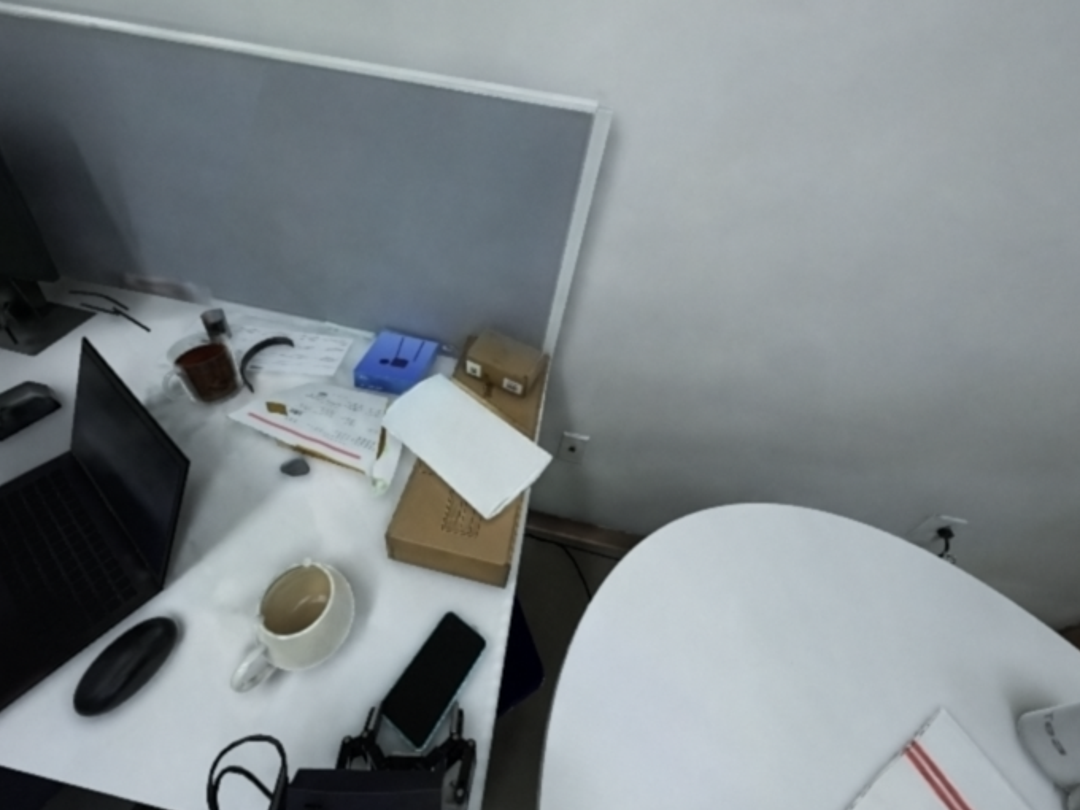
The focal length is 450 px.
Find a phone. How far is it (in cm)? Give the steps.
Pixel: (432, 683)
Edges: (408, 664), (457, 695)
Size in pixels = √((457 − 408)² + (695 − 664)²) = 58 px
True size ≈ 7.1 cm
Distance from the camera = focal length × true size ÷ size in pixels = 450 × 7.1 ÷ 58 = 55.1 cm
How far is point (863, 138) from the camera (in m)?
0.643
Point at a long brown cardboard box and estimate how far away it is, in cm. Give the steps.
Pixel: (453, 524)
Edges: (397, 505), (515, 539)
Size in pixels = √((515 − 397)² + (539 − 505)²) = 123 px
True size ≈ 17.9 cm
Distance from the camera = focal length × true size ÷ size in pixels = 450 × 17.9 ÷ 123 = 65.5 cm
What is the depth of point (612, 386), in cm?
104.4
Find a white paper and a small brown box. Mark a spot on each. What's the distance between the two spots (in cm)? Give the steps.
White paper: at (485, 464), depth ≈ 70.1 cm
Small brown box: at (497, 353), depth ≈ 85.2 cm
Difference in the image plane ≈ 17.0 cm
Depth difference = 85.2 − 70.1 = 15.1 cm
Straight-line distance = √(difference in the image plane² + depth difference²) = √(17.0² + 15.1²) = 22.7 cm
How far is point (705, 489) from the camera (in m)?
1.222
